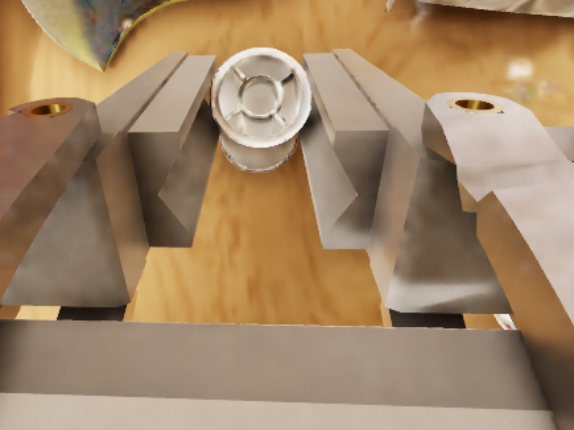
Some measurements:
proximity winner pixel (x=548, y=223) vs the thread spool located at (x=279, y=94):
Pixel (x=548, y=223)
pixel (x=218, y=87) depth (from camera):
3.6 inches
camera range to pixel (x=536, y=0):
4.8 inches
pixel (x=124, y=389) depth from viewpoint:
0.8 inches
pixel (x=75, y=377) depth estimate:
0.8 inches
estimated depth of pixel (x=516, y=222):
1.1 inches
